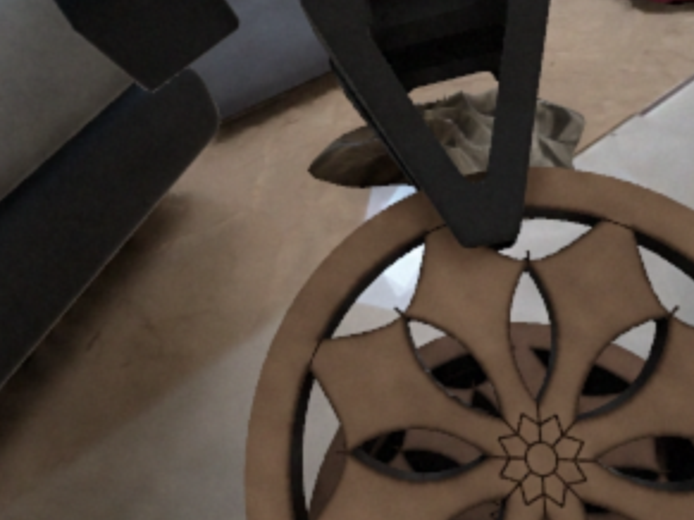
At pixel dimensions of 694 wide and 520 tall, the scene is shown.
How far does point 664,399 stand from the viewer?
119mm

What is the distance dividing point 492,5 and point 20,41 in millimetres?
257

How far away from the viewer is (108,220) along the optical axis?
336mm

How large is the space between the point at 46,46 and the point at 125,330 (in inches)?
7.03

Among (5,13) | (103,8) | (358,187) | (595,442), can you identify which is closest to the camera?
(595,442)

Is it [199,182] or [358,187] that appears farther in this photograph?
[199,182]

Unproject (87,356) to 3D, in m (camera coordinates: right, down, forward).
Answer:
(-0.161, 0.058, 0.369)

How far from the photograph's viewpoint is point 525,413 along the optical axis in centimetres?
12.5

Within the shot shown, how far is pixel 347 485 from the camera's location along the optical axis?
131 millimetres

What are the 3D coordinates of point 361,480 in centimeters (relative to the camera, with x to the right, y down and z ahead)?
(0.4, 4.9, 13.1)

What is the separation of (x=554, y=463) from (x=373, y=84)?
0.10 m

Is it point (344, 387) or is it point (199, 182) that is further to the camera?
point (199, 182)

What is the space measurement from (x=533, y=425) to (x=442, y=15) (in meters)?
0.10

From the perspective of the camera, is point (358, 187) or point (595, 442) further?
point (358, 187)

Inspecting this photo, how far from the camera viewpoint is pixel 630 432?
120 millimetres

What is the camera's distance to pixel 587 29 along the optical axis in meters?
0.46

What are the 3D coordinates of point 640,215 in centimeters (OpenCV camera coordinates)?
(7.1, -1.1, 12.6)

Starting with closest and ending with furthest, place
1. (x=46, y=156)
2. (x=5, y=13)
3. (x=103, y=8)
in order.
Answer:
(x=103, y=8)
(x=5, y=13)
(x=46, y=156)

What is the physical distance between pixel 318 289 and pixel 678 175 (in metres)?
0.29

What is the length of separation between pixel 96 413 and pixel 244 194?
18.0cm

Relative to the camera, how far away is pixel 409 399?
0.13 metres

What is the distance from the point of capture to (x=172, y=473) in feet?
0.98

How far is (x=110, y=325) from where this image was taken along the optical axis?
38.1cm
